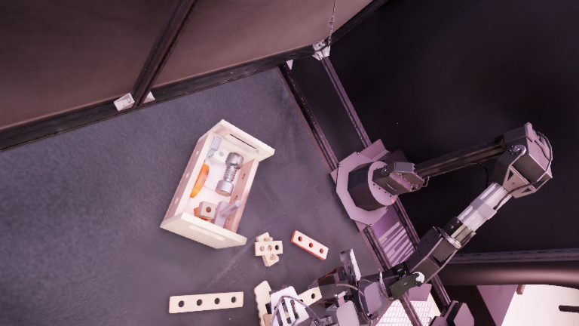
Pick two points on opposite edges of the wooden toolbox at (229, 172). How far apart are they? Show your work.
True size ≈ 23.0 cm
Edges: (199, 242), (247, 133)
Apparent size = √((247 − 199)² + (242 − 133)²) = 119 px
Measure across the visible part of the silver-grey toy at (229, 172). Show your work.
True size ≈ 9.4 cm
Edges: (222, 195), (236, 153)
Apparent size = √((236 − 222)² + (195 − 153)²) = 44 px
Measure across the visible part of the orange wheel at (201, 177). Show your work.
True size ≈ 6.8 cm
Edges: (193, 197), (207, 164)
Apparent size = √((207 − 193)² + (197 − 164)²) = 36 px
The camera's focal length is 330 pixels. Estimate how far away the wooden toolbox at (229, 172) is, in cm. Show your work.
Depth = focal length × true size / apparent size = 330 × 23.0 / 119 = 63.8 cm
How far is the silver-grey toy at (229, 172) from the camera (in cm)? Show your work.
Depth = focal length × true size / apparent size = 330 × 9.4 / 44 = 70.5 cm
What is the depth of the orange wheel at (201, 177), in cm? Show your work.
Depth = focal length × true size / apparent size = 330 × 6.8 / 36 = 62.3 cm
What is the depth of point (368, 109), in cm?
105.3
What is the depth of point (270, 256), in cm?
74.8
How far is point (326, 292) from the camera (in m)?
0.825
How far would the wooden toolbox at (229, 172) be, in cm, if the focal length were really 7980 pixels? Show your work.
Depth = focal length × true size / apparent size = 7980 × 23.0 / 119 = 1542.4 cm
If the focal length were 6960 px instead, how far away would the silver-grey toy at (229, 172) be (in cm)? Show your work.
Depth = focal length × true size / apparent size = 6960 × 9.4 / 44 = 1486.9 cm
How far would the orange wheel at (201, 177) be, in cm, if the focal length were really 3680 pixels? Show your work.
Depth = focal length × true size / apparent size = 3680 × 6.8 / 36 = 695.1 cm
